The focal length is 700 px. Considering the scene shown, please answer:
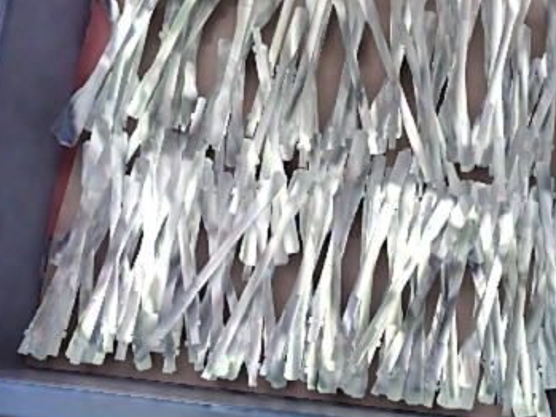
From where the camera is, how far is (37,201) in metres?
0.338

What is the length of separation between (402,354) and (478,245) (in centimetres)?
6.1

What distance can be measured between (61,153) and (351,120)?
14.0 cm

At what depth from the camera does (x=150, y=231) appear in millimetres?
318

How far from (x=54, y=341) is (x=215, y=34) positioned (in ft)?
0.540

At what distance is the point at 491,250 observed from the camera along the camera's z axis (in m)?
0.309

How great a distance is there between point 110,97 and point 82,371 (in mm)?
126

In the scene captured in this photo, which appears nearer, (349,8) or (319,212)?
(319,212)

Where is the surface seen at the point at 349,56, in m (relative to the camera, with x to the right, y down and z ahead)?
(0.034, -0.071, 0.332)

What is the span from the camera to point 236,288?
33.6 centimetres

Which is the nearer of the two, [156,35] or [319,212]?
[319,212]

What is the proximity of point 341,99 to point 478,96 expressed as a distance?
0.073m

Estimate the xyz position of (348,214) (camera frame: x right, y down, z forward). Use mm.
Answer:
(32, 3, 319)

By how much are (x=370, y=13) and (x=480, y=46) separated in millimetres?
62

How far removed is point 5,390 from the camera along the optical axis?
0.262 meters

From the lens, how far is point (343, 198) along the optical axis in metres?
0.314

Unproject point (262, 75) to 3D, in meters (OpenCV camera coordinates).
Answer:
(-0.006, -0.061, 0.332)

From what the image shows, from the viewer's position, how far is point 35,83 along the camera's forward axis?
1.073 feet

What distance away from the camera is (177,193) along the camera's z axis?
32.1 cm

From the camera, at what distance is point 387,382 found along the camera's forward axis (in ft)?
0.981
